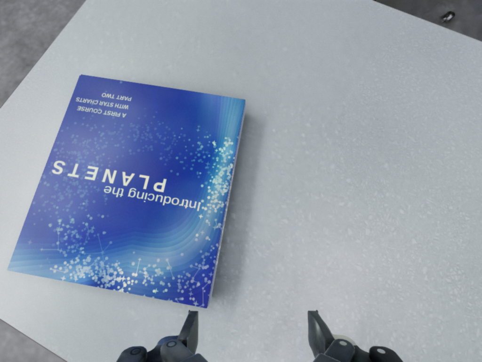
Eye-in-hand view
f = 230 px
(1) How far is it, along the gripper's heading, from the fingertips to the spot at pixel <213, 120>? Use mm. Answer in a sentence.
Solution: The remaining forward travel before the fingers are even with the spot at pixel <213, 120> is 69 mm.
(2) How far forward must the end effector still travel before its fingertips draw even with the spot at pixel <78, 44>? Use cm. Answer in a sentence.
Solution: The forward distance from the fingertips along the tool axis to the spot at pixel <78, 44> is 12.4 cm.
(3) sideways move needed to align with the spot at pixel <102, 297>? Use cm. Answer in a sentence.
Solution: I need to move sideways to line up with the spot at pixel <102, 297>, and the move is 16.8 cm left.
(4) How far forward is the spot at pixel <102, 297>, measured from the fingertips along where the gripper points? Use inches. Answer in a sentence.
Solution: The axial distance from the jaws to the spot at pixel <102, 297> is 3.0 in.
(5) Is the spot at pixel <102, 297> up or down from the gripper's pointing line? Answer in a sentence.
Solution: For pointing at the spot at pixel <102, 297>, the required vertical shift in the gripper's frame is down.
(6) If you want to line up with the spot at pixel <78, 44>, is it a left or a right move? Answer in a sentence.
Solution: Relative to the gripper, the spot at pixel <78, 44> is on the left.
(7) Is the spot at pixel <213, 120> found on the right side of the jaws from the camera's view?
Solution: nope
